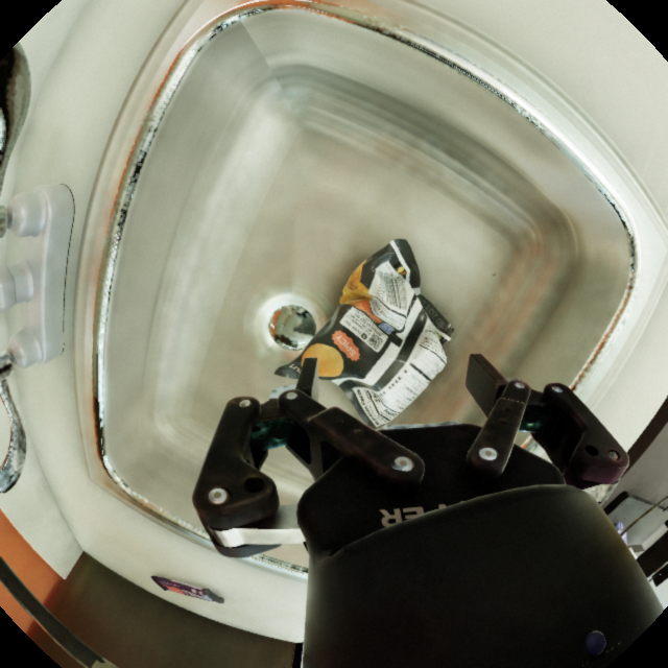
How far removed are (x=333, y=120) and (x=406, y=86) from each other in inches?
3.03

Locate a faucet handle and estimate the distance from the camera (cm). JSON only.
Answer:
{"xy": [20, 442], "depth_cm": 12.8}

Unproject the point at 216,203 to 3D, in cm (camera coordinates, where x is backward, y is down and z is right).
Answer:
(-21.3, -10.7, -9.6)

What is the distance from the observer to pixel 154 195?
15.0 centimetres

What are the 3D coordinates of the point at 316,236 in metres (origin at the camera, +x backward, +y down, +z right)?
(-0.235, -0.080, -0.014)

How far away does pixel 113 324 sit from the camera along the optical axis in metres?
0.169

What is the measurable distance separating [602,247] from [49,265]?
1.233 ft

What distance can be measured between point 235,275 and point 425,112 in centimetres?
20.3

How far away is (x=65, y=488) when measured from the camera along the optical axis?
10.47 inches

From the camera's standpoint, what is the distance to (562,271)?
0.194 m

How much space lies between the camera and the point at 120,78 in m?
0.097

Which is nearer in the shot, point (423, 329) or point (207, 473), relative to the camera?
point (207, 473)

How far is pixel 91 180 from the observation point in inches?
4.77

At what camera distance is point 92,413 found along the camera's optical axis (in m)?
0.187

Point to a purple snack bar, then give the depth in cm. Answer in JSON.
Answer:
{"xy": [176, 586], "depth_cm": 31.8}

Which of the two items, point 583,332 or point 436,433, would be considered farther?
point 583,332

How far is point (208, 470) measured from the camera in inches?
2.94

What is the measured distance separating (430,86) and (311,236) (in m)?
0.149
